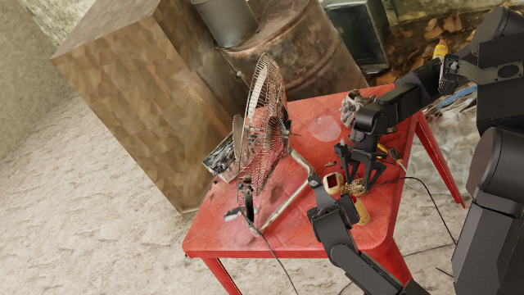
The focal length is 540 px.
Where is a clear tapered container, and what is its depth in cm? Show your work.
Location: (317, 127)
Edge pixels: (314, 118), (335, 140)
Apparent size = sqrt((335 - 314)^2 + (140 - 118)^2) = 30 px
Physical size: about 10.6 cm
Depth = focal length * physical size / apparent size = 540 * 10.6 / 30 = 190.8 cm
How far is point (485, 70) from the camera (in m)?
1.08
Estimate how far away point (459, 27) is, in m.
3.00
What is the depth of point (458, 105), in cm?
253.3
